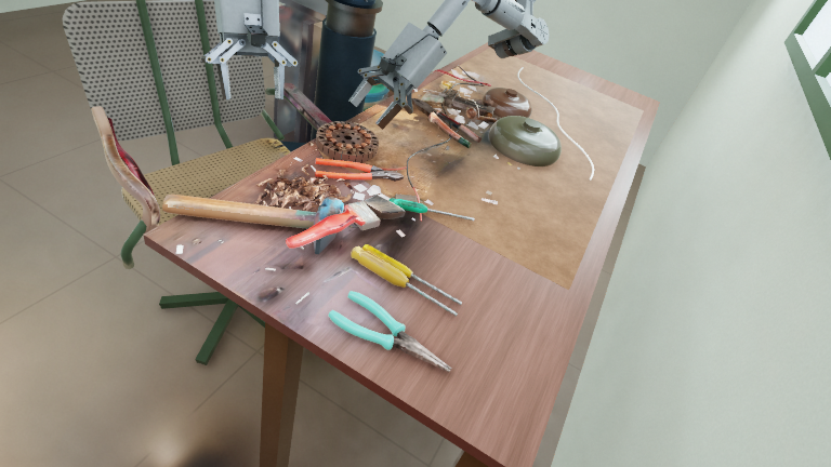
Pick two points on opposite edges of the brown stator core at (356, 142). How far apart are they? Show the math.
Real size ≈ 12.6 cm
Edge pixels: (316, 137), (378, 145)
Apparent size = √((378 - 316)² + (145 - 137)²) = 63 px
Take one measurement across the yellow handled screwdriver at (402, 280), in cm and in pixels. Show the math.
Real size ≈ 19.0 cm
Edge pixels: (351, 250), (457, 314)
Apparent size = √((457 - 351)² + (314 - 250)²) = 124 px
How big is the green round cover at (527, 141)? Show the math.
Real size ≈ 17.3 cm
Edge pixels: (490, 129), (560, 152)
Apparent size = √((560 - 490)² + (152 - 129)²) = 74 px
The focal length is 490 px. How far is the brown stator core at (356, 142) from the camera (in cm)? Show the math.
Distance from the camera = focal length × real size / apparent size = 490 × 12.6 / 63 = 98.0 cm
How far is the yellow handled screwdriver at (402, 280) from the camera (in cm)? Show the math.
Distance from the camera = focal length × real size / apparent size = 490 × 19.0 / 124 = 75.1 cm
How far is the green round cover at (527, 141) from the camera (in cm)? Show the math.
Distance from the camera = focal length × real size / apparent size = 490 × 17.3 / 74 = 114.6 cm
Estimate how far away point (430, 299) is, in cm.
73.2
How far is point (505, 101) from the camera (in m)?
1.28
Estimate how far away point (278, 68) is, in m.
0.85
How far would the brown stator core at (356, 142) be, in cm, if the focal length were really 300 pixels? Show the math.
Distance from the camera = focal length × real size / apparent size = 300 × 12.6 / 63 = 60.0 cm
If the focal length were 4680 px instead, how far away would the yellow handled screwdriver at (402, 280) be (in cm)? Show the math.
Distance from the camera = focal length × real size / apparent size = 4680 × 19.0 / 124 = 717.1 cm
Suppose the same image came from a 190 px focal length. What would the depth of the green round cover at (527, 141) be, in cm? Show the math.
Distance from the camera = focal length × real size / apparent size = 190 × 17.3 / 74 = 44.4 cm
